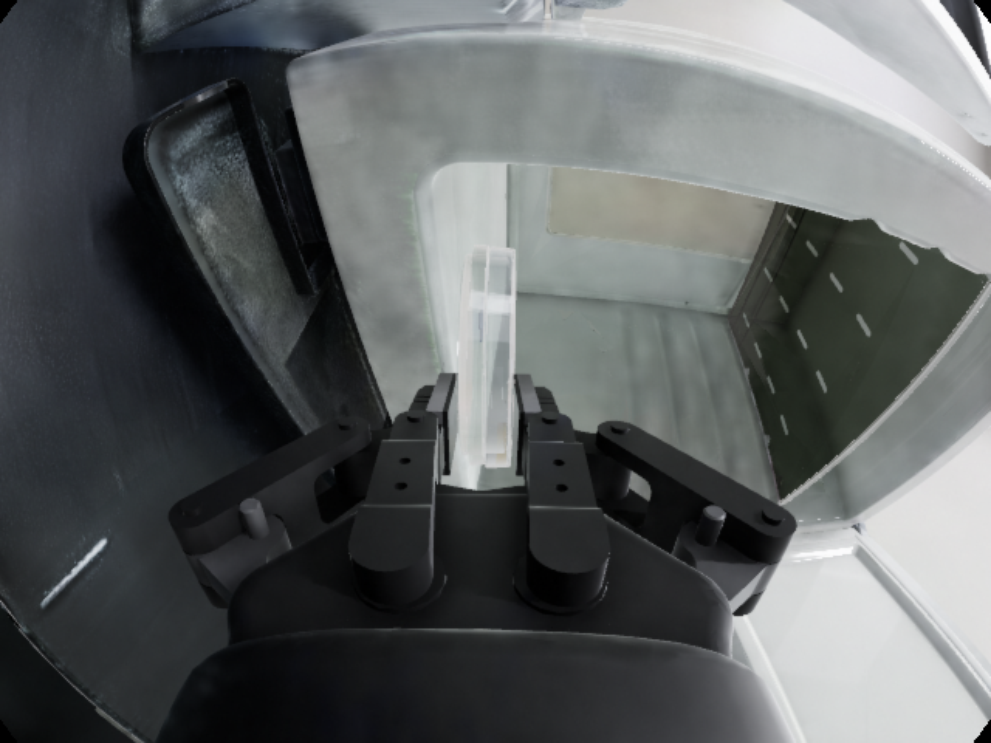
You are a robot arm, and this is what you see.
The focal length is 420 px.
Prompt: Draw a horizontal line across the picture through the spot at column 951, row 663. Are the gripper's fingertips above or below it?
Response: Above.

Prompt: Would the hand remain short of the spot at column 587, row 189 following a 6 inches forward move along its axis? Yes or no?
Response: Yes.

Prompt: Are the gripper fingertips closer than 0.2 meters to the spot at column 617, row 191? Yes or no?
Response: No.

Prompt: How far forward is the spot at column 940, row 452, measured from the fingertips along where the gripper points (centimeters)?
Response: Around 0.9 centimeters.

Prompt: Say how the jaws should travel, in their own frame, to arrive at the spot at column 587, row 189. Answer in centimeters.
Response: Right: 9.4 centimeters, then up: 10.4 centimeters, then forward: 25.6 centimeters.

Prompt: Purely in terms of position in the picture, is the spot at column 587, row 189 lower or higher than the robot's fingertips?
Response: Higher.

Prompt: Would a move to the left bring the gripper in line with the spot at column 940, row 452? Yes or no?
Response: No.

